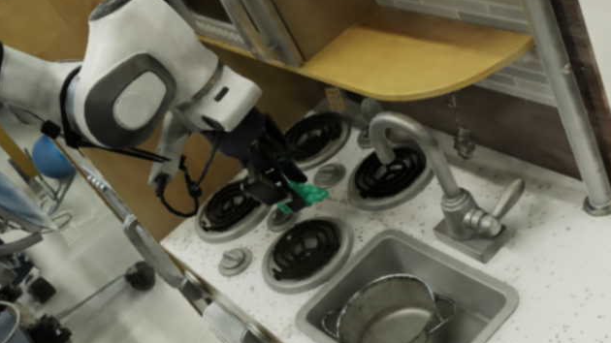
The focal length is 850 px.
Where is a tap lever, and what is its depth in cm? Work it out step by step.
Position in the image: (510, 194)
Opposite edges: (476, 232), (524, 184)
Apparent size = √((524 − 476)² + (232 − 184)²) = 68 px
Real size ≈ 8.0 cm
Depth = focal length × real size / apparent size = 850 × 8.0 / 68 = 100.0 cm
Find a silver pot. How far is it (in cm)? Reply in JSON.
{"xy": [373, 327], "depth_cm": 110.3}
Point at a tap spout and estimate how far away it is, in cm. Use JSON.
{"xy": [378, 140], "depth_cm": 100.3}
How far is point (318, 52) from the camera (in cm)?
102.7
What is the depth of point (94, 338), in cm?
221.4
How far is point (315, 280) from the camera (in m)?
1.10
